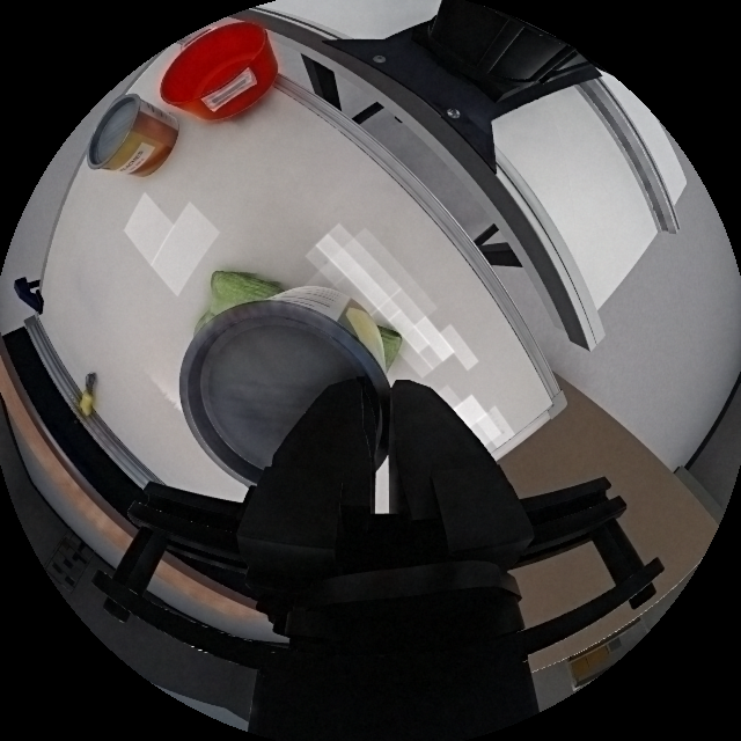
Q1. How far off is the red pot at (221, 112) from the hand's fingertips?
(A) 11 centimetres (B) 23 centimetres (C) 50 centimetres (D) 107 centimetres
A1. B

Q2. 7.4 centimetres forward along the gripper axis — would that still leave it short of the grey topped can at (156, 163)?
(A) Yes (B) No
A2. A

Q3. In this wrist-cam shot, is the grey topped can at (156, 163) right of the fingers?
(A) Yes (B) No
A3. B

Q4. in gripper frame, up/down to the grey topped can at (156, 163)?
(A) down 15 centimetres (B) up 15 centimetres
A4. B

